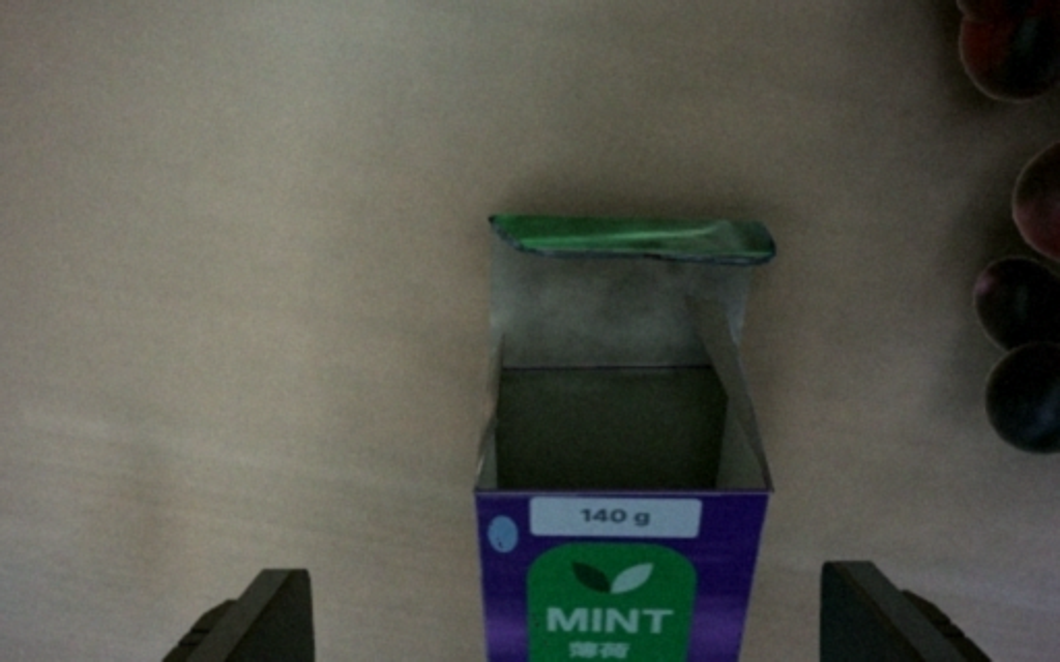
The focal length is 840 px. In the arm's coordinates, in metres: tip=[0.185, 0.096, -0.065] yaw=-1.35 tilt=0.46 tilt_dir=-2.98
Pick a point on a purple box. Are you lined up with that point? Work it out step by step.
Purple box: at (601, 470)
Spot straight below the gripper: (564, 528)
Error right in the image ≈ 0.008 m
Error up in the image ≈ -0.022 m, ignoring height (the point only appears above the landing spot because of the viewpoint)
Image right, in the arm's axes = (cos(yaw), sin(yaw)) = (cos(-1.35), sin(-1.35)) = (0.219, -0.976)
Image up, in the arm's axes = (-sin(yaw), cos(yaw)) = (0.976, 0.219)
Move = error right × image right + error up × image up = 0.008 × (0.219, -0.976) + (-0.022) × (0.976, 0.219) = (-0.020, -0.013) m
New position = tip + move = (0.185, 0.096) + (-0.020, -0.013) = (0.165, 0.083) m
Length of the move = √((-0.020)² + (-0.013)²) = 0.024 m
Lined up (within 0.02 m)? 0.024 ≥ 0.02, so no
